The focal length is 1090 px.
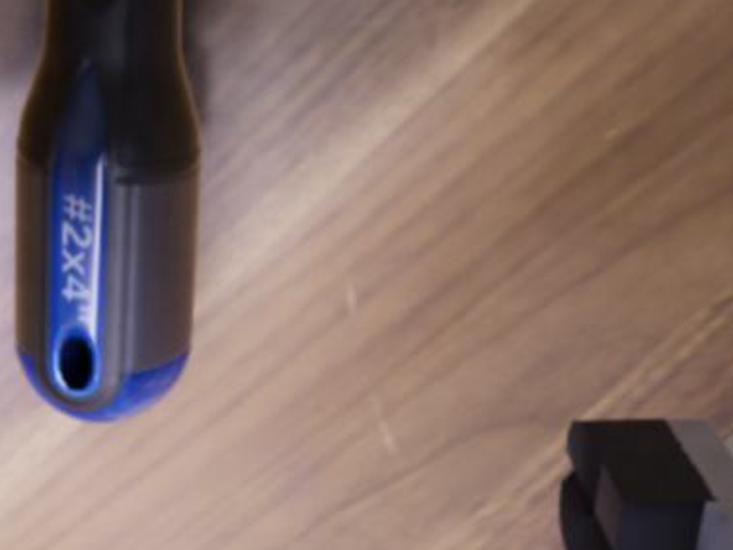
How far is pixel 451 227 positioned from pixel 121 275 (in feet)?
0.243

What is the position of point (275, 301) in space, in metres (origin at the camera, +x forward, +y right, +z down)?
(0.231, -0.019, 0.006)

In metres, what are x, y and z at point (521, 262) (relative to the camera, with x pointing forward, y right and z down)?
(0.235, 0.032, -0.003)

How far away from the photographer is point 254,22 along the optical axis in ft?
0.668

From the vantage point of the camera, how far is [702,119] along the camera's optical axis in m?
0.225

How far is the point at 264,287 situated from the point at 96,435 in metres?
0.052

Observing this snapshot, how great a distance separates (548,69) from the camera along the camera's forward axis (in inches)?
8.50

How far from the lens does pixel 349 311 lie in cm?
23.5

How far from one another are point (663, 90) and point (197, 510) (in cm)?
13.7

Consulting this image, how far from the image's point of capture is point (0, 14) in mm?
196

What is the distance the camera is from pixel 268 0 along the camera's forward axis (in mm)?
202

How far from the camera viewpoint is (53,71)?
17.8 centimetres

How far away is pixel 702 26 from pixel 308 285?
0.306 feet

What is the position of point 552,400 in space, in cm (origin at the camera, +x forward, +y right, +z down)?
(25.1, 4.0, 2.7)

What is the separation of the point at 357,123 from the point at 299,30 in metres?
0.023

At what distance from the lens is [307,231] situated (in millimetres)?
225

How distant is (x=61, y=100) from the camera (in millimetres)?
177
